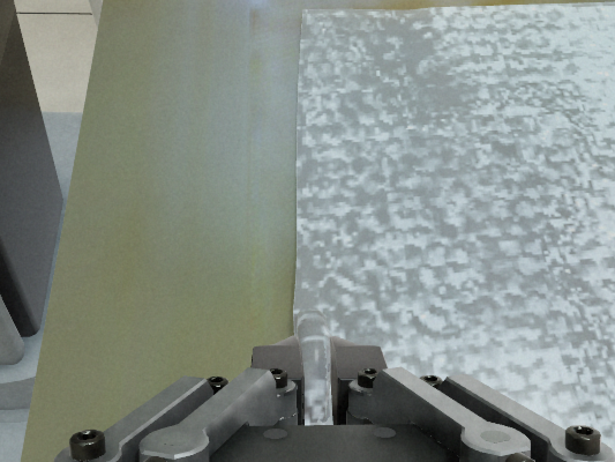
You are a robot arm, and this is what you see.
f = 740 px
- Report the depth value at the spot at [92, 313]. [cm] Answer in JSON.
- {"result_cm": 24.5}
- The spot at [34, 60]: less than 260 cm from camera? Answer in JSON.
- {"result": true}
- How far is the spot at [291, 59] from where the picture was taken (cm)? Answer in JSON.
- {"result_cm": 30.4}
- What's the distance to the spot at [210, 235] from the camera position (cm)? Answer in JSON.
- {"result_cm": 26.1}
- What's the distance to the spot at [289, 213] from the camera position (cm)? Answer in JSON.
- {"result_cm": 26.6}
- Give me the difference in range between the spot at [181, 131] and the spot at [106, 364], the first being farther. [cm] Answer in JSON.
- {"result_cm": 4.8}
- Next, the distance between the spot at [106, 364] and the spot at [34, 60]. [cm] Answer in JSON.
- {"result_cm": 117.0}
